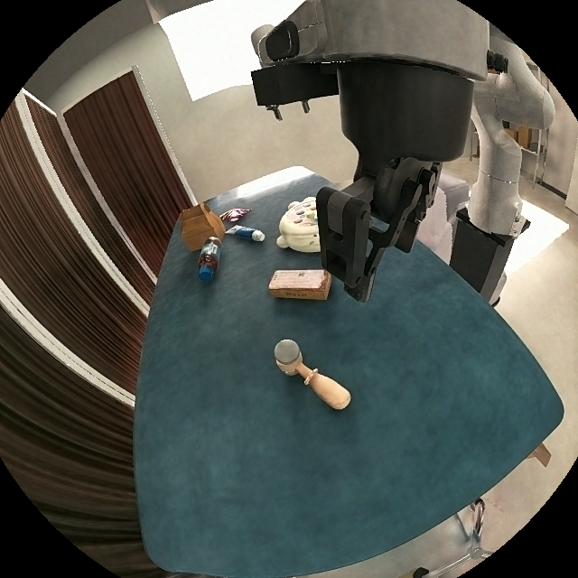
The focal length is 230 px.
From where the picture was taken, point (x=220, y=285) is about 54.6 centimetres away.
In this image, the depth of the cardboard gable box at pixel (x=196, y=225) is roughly 67.4 centimetres.
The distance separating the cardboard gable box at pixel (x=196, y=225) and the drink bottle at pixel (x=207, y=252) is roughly 16.8 centimetres.
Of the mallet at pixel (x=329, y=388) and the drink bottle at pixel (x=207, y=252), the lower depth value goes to the mallet.
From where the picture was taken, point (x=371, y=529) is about 15.0 centimetres away.
